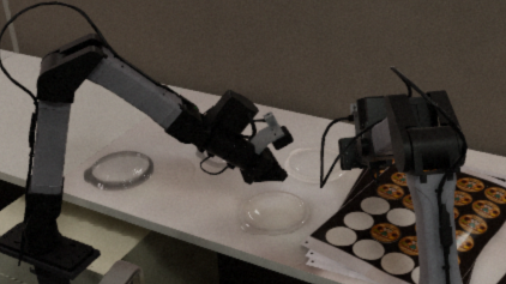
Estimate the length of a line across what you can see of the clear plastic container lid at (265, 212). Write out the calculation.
Physical size ≈ 15.3 cm
Endpoints: (238, 212), (309, 212)
Size in pixels = 309 - 238 = 71 px
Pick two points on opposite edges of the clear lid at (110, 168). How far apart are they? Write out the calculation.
Physical size ≈ 15.9 cm
Endpoints: (87, 168), (153, 168)
Size in pixels = 153 - 87 = 66 px
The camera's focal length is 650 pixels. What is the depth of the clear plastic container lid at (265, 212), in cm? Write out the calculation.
Distance = focal length * physical size / size in pixels = 650 * 15.3 / 71 = 140.1 cm
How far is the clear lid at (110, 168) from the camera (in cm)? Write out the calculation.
Distance = focal length * physical size / size in pixels = 650 * 15.9 / 66 = 156.6 cm
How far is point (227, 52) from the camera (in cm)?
184.7
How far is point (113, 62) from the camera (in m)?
1.141
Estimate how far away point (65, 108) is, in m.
1.151
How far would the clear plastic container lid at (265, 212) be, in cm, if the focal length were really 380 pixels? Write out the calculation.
Distance = focal length * physical size / size in pixels = 380 * 15.3 / 71 = 81.9 cm
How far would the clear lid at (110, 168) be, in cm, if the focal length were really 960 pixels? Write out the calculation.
Distance = focal length * physical size / size in pixels = 960 * 15.9 / 66 = 231.3 cm
